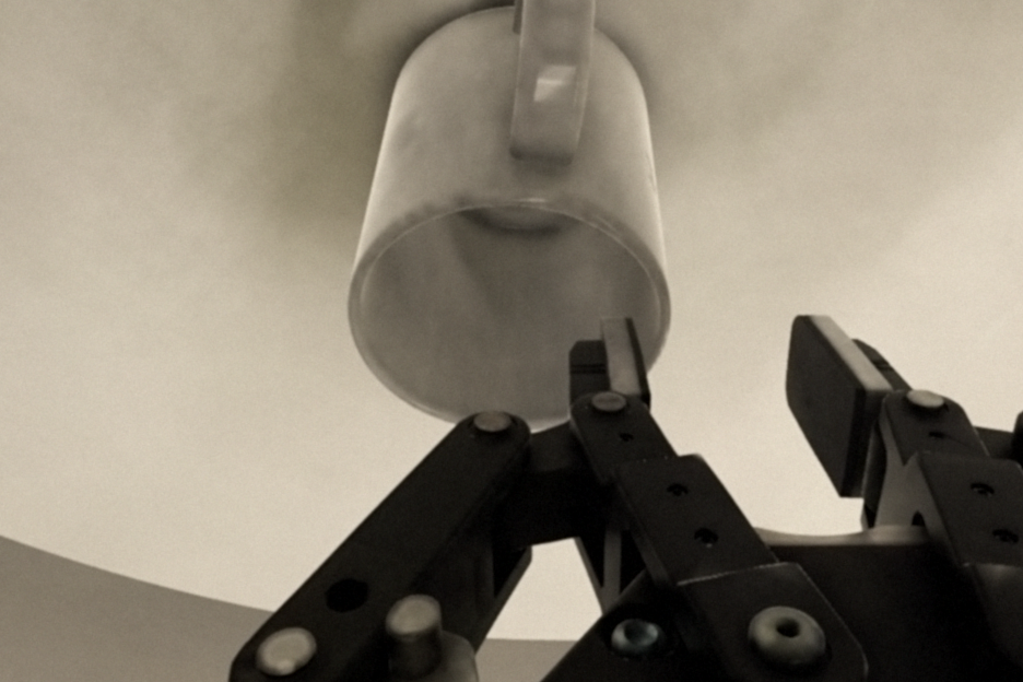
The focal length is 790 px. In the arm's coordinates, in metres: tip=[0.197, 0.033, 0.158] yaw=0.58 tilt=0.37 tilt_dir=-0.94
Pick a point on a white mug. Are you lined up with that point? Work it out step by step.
White mug: pixel (444, 284)
Where the gripper would land: (647, 89)
Offset right in the picture ≈ -0.066 m
Offset up in the picture ≈ -0.040 m
Picture right, in the arm's axes = (cos(yaw), sin(yaw)) = (cos(0.58), sin(0.58)) = (0.836, 0.548)
Picture up, in the arm's axes = (-sin(yaw), cos(yaw)) = (-0.548, 0.836)
Move = offset right × picture right + offset up × picture up = -0.066 × (0.836, 0.548) + (-0.040) × (-0.548, 0.836) = (-0.033, -0.070) m
Target = tip + move = (0.197, 0.033) + (-0.033, -0.070) = (0.164, -0.037) m
Length of the move = √((-0.033)² + (-0.070)²) = 0.077 m
Lined up (within 0.02 m)? 0.077 ≥ 0.02, so no
